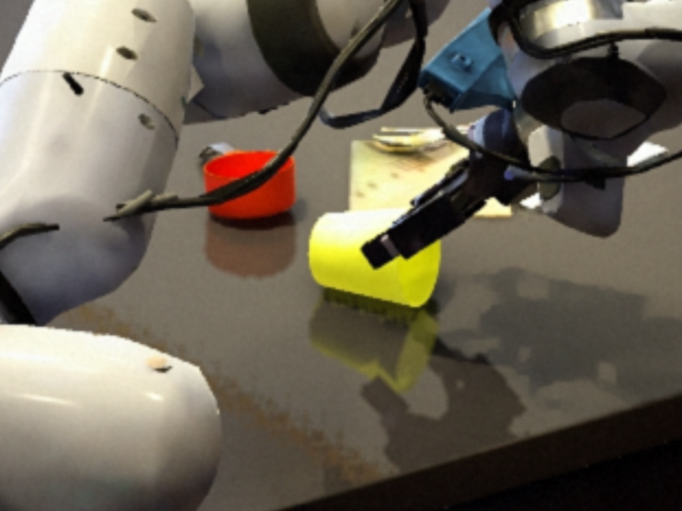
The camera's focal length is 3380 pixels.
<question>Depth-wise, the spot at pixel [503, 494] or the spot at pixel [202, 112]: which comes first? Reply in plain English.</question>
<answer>The nearer one is the spot at pixel [202, 112].</answer>
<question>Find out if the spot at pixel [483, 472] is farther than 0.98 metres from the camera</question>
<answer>Yes</answer>
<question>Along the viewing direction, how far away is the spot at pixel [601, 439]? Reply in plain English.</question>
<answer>2.44 metres, roughly.</answer>
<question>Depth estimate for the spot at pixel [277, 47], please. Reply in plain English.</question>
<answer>Around 1.97 metres.</answer>
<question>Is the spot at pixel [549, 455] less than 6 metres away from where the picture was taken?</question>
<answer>Yes</answer>
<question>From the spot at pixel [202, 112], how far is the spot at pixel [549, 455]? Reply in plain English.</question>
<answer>My estimate is 0.51 metres.</answer>
